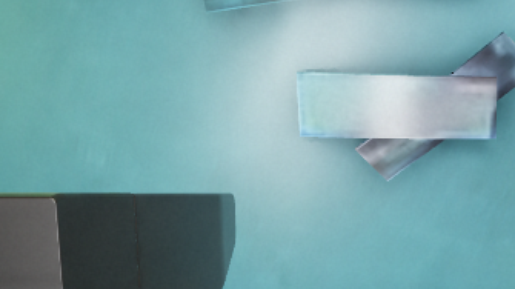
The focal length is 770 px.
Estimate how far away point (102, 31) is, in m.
0.218
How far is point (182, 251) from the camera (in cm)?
12.2
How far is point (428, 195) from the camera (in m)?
0.234
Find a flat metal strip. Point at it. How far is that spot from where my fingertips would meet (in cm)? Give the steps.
Where the fingertips would meet: at (400, 211), depth ≈ 15.8 cm
Flat metal strip: at (497, 59), depth ≈ 21.7 cm
Ahead = object depth − fingertip depth = 21.7 − 15.8 = 5.9 cm
Right of the fingertips ≈ 3.0 cm
Down from the fingertips ≈ -3.2 cm
Total distance = √(ahead² + right² + down²) = √(5.9² + 3.0² + (-3.2)²) = 7.4 cm
